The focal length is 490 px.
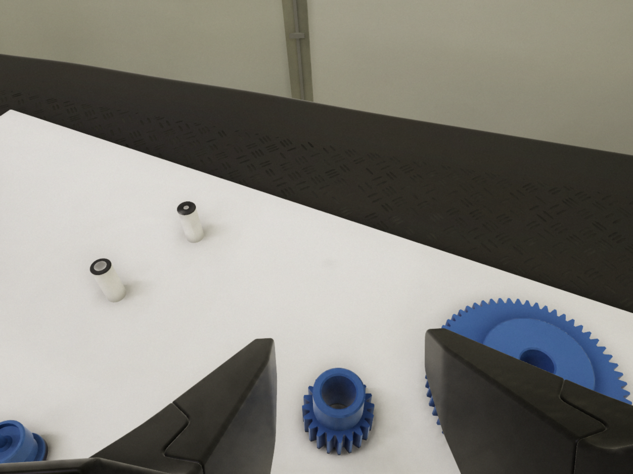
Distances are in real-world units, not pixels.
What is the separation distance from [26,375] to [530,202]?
224 millimetres

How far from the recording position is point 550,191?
0.788 feet

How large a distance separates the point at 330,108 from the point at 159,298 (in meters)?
0.152

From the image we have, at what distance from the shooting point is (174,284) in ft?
0.652

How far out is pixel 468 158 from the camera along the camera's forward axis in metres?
0.257

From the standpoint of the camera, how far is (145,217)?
0.224 meters

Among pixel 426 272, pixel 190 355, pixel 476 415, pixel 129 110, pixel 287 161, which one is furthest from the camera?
pixel 129 110

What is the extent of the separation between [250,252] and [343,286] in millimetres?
43

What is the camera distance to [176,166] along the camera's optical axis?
24.7cm

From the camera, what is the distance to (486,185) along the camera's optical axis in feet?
0.800

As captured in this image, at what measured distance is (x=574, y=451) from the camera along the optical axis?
0.056 metres

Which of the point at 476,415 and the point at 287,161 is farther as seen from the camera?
the point at 287,161

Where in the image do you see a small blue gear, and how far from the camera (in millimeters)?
[323, 395], 153 millimeters

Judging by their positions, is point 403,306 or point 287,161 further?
point 287,161

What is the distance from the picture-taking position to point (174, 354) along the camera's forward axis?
178mm

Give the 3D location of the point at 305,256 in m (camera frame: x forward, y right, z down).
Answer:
(0.207, -0.004, 0.008)

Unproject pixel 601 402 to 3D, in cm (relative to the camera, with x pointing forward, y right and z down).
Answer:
(6.5, 3.8, 2.2)

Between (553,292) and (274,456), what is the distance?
12.2 cm
